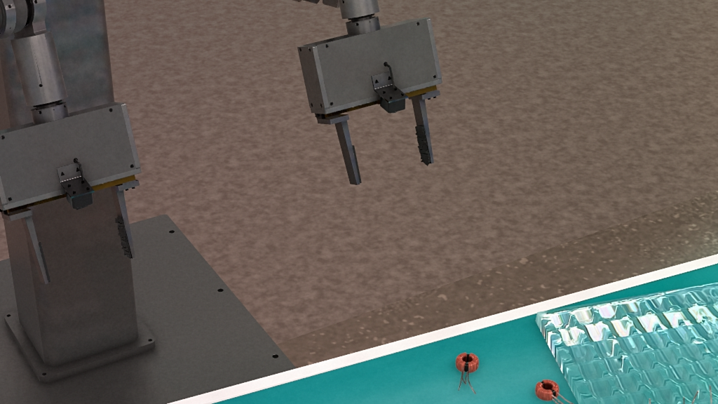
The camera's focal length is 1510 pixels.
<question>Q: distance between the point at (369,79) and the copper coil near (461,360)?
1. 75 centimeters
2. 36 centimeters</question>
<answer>2</answer>
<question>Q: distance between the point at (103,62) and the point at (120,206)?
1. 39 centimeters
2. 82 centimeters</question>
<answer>1</answer>
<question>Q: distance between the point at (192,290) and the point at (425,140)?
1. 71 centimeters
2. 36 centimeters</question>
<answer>1</answer>
